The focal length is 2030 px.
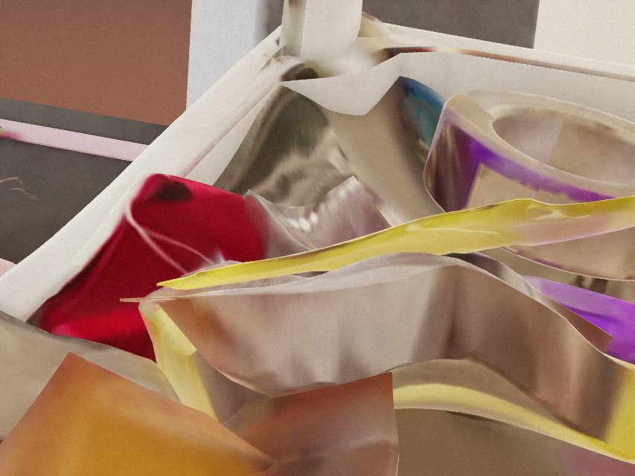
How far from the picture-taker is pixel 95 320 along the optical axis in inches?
14.33

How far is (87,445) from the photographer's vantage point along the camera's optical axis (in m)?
0.248

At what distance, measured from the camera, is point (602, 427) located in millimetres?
311

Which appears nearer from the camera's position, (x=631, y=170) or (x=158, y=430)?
(x=158, y=430)

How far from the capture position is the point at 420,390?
0.314m

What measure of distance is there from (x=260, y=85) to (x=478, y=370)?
196 mm

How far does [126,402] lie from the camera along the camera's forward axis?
10.16 inches

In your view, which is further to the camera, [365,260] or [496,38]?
[496,38]

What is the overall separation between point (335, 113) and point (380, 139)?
0.013m

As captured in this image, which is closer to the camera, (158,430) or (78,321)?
(158,430)

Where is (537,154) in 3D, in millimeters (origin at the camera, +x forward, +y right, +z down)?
(476, 51, -20)

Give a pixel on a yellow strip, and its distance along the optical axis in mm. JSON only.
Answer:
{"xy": [473, 224], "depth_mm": 336}

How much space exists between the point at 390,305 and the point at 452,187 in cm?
16.6

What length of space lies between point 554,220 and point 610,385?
0.041 m

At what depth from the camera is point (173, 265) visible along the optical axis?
39.3 cm

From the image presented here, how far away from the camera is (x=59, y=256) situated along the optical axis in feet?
1.280

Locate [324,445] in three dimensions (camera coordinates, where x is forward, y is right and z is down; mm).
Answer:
(263, 1, 27)

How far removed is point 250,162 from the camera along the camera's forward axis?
1.517 feet
